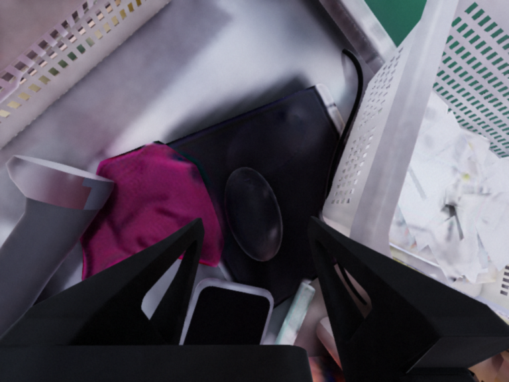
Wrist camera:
With respect to the fingers, the white scrap basket near (x=406, y=79) is located on the right.
Reaching the black mouse near (x=265, y=231) means the fingers travel 1.0 centimetres right, 4.2 centimetres down and 3.4 centimetres forward.
To touch the pale rectangular bar near (x=304, y=288), the robot must shift its gripper 6.0 centimetres right, 12.5 centimetres down and 2.4 centimetres forward.
To center on the white basket near (x=50, y=85), the arm must translate left.
For the fingertips to be even with the white scrap basket near (x=406, y=79), the arm must advance 6.4 centimetres.
The approach depth from the fingertips to the white basket near (x=50, y=85) is about 9.0 centimetres.
Along the tool axis, the spot at (x=467, y=134) sits beyond the tool tip by 17.0 centimetres.
The horizontal offset in the image from the tool tip to the spot at (x=215, y=203) is 4.5 centimetres left.
